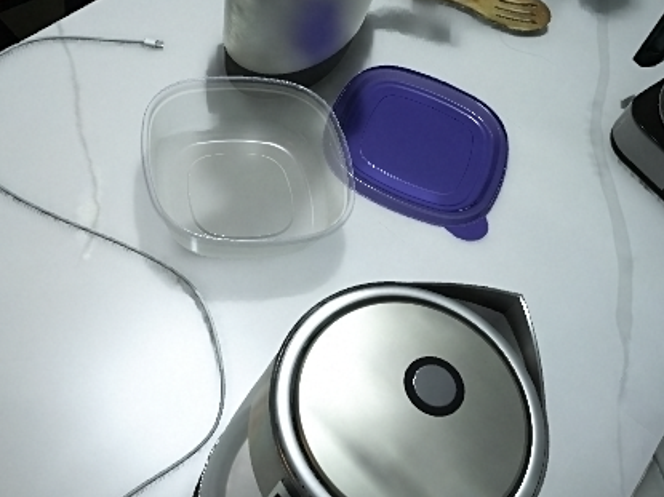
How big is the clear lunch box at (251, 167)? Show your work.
Physical span ≈ 16.7 cm
Opposite edges: (142, 167), (352, 167)
Span in pixels = 352 - 142 = 210 px
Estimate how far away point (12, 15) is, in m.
1.929
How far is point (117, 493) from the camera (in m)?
0.513
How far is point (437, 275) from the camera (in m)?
0.659
